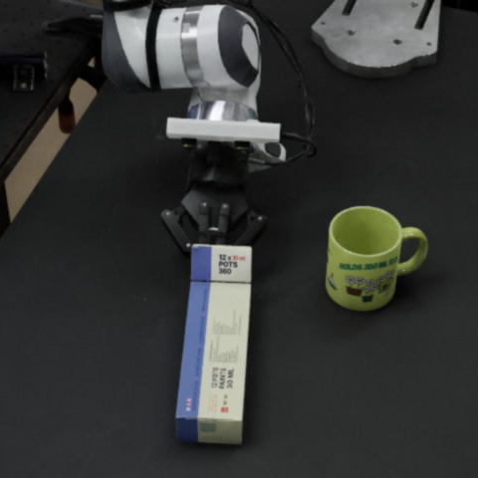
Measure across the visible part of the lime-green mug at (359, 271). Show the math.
Real size ≈ 12.5 cm
Edges: (341, 306), (391, 215)
Size in pixels = sqrt((391 - 341)^2 + (306 - 215)^2) = 104 px
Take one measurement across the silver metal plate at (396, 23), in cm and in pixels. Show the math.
Real size ≈ 18.6 cm
Edges: (310, 38), (438, 38)
Size in pixels = 438 - 310 = 128 px
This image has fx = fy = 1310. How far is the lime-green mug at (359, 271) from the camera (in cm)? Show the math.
Distance = focal length * real size / size in pixels = 1310 * 12.5 / 104 = 157.5 cm
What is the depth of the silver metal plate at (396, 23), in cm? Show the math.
Distance = focal length * real size / size in pixels = 1310 * 18.6 / 128 = 190.4 cm
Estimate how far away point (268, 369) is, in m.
1.509
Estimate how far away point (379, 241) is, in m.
1.588
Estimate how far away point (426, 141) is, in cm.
178.8
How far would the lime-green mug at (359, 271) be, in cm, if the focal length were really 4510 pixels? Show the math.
Distance = focal length * real size / size in pixels = 4510 * 12.5 / 104 = 542.1 cm
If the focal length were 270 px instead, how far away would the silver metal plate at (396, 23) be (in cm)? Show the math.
Distance = focal length * real size / size in pixels = 270 * 18.6 / 128 = 39.2 cm
